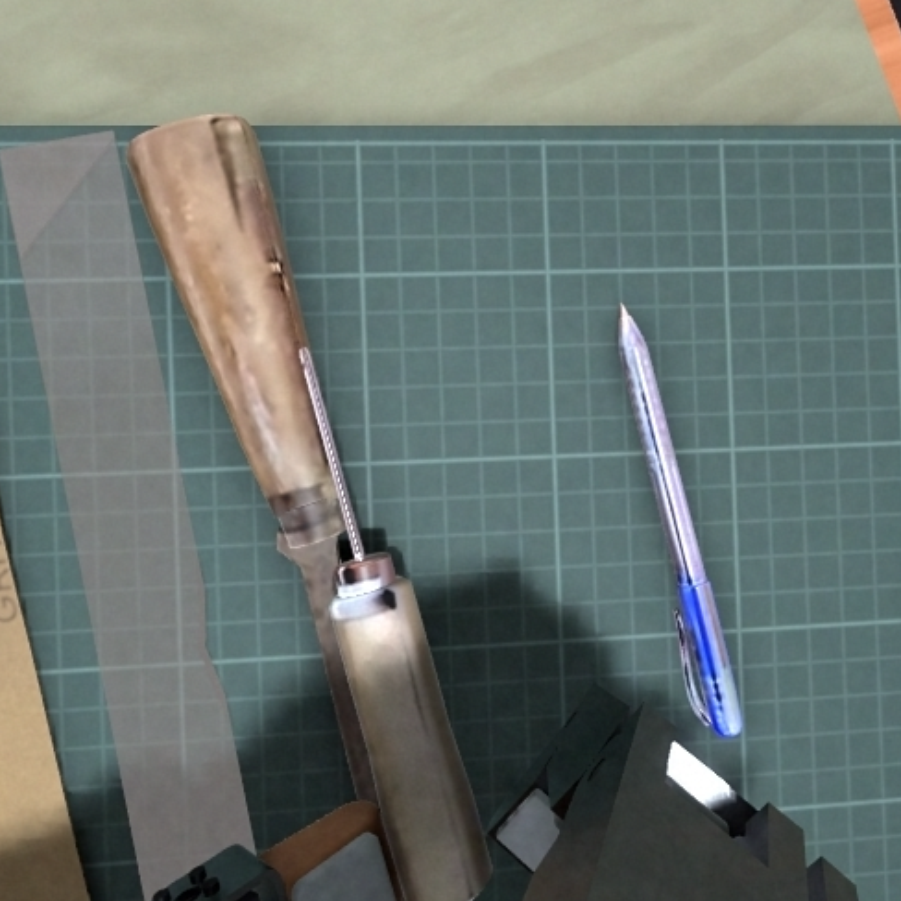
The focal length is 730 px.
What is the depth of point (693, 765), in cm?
12.8
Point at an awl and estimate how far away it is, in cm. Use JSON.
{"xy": [416, 815], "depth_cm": 18.3}
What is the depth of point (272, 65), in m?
0.241
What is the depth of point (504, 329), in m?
0.240
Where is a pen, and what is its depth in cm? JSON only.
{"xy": [663, 455], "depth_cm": 23.7}
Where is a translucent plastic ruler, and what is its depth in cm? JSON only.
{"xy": [109, 407], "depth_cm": 22.9}
